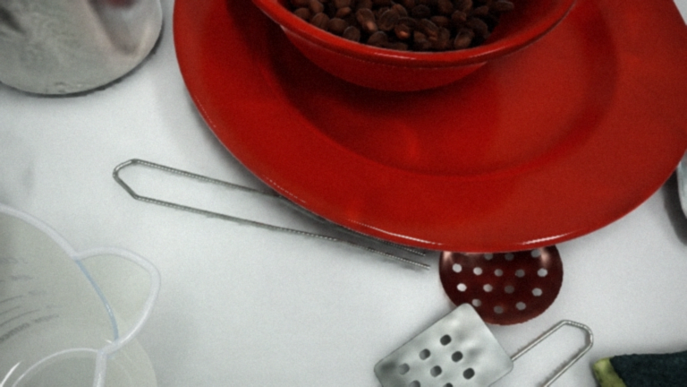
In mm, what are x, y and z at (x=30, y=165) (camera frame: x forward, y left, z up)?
(213, 136, 12)

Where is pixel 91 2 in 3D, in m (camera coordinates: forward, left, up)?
(0.196, 0.101, 0.077)

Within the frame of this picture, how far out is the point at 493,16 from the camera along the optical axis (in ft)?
0.747

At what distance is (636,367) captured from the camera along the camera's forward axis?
0.579 ft

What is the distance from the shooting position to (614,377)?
0.178 metres

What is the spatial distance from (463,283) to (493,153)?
0.219 feet

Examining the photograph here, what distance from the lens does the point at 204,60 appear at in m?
0.217

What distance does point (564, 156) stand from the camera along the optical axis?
21.7 centimetres

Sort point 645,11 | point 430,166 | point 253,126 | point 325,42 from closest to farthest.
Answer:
point 325,42, point 253,126, point 430,166, point 645,11

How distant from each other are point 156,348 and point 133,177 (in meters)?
0.075

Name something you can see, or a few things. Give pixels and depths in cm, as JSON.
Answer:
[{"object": "round skimmer", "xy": [511, 318], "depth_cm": 18.7}, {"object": "slotted metal spatula", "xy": [475, 348], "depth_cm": 18.1}]

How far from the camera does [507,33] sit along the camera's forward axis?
0.236 meters

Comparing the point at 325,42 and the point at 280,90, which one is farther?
the point at 280,90

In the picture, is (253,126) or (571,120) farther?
(571,120)

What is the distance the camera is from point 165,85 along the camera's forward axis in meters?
0.238

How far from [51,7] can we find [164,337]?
5.23 inches

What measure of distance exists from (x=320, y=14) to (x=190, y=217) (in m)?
0.105

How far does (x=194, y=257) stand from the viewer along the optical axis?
199 millimetres
